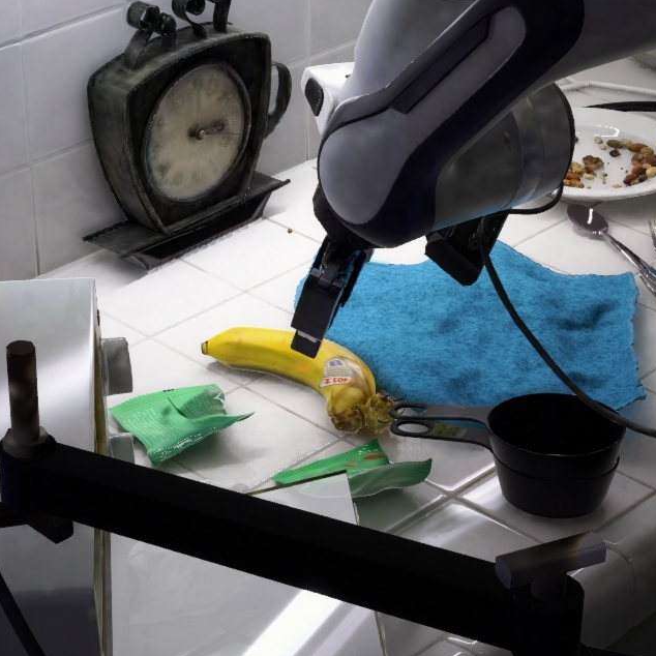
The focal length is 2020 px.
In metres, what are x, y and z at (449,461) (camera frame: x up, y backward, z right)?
(-0.101, -1.529, 0.092)

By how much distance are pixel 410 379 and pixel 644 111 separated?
1.902 feet

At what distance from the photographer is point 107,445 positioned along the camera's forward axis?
54.02 inches

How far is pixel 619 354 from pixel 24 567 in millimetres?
703

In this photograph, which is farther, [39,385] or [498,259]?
[498,259]

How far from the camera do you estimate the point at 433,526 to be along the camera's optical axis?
145.6 centimetres

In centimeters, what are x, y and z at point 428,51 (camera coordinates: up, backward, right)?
(16.9, -123.2, 6.1)

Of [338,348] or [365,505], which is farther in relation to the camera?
[338,348]

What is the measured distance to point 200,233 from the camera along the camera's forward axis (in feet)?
5.99

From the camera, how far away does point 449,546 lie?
143.4 centimetres

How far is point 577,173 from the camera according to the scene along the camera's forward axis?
76.21 inches

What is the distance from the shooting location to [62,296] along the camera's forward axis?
4.405ft

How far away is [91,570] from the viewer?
42.44 inches

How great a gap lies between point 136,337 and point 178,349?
4.1 centimetres

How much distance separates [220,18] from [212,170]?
0.14 meters

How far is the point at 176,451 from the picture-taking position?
1515mm

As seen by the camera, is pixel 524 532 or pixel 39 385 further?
pixel 524 532

